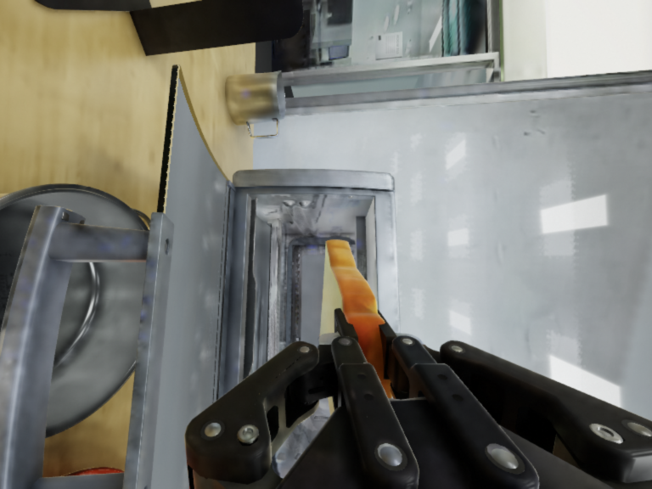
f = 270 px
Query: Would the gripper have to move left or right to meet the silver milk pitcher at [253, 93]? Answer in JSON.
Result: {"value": "left"}
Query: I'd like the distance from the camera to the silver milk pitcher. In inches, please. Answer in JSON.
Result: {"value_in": 16.6}
